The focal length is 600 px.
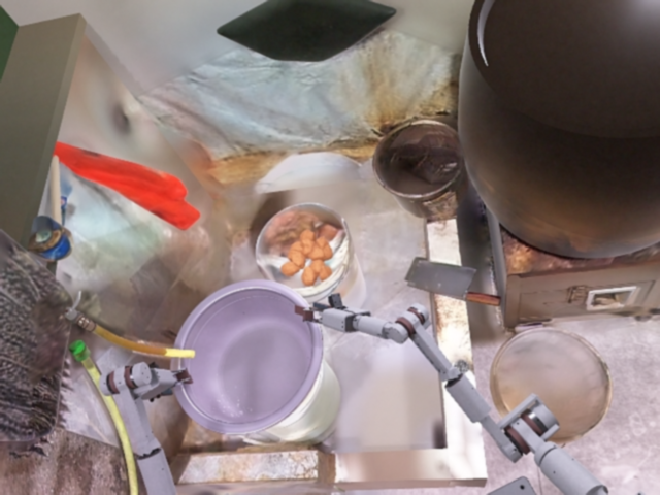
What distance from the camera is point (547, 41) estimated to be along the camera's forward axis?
4.115ft

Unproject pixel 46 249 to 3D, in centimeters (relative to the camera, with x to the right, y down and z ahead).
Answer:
(-60.4, 0.3, 127.6)

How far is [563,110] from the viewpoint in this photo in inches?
46.04

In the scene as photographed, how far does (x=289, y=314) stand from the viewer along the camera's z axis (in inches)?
64.37

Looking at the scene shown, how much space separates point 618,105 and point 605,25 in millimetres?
210

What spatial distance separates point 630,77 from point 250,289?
1006 millimetres

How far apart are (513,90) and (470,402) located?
0.660m

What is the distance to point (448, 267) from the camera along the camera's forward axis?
185.2cm

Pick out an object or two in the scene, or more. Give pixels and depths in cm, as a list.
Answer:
- orange hose (142, 348): 144.7 cm
- cleaver (433, 273): 185.4 cm
- red bag (160, 193): 166.9 cm
- yellow-green hose (131, 458): 151.9 cm

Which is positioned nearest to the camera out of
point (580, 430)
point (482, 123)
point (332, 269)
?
point (482, 123)

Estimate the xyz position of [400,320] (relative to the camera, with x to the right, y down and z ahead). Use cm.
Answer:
(15.3, 15.7, 129.3)

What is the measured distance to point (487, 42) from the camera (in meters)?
1.291

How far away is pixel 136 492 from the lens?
152.3cm

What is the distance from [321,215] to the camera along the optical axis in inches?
72.67

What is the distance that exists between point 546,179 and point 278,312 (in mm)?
791

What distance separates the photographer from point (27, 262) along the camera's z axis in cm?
119.5

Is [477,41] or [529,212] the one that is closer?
[477,41]

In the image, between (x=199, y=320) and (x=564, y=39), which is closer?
(x=564, y=39)
